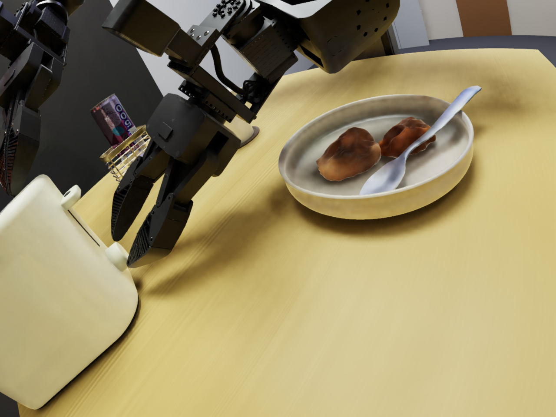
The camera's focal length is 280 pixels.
Prompt: How far do you reckon the point at (x=128, y=356) is from the silver spoon at (x=385, y=177)?
(A) 0.292 metres
(B) 0.199 metres
Response: (A)

Prompt: Find how much deeper the metal wire utensil holder at (x=110, y=156) is than the silver spoon at (x=385, y=177) in this image.
(A) 0.233 metres
(B) 0.423 metres
Response: (A)

Prompt: Camera-to-point at (x=322, y=210) range?
(A) 0.125 metres
(B) 0.035 metres
(C) 0.236 metres
(D) 0.066 metres
Response: (C)

Prompt: The point at (x=278, y=137) farther than the point at (x=294, y=193) by?
(A) 0.095 metres
(B) 0.181 metres
(C) 0.050 metres
(D) 0.346 metres
Response: (B)

Prompt: I want to know how far the point at (x=76, y=107) is from the camera.
(A) 0.561 metres
(B) 1.184 metres
(C) 0.266 metres
(D) 2.498 metres
Response: (B)

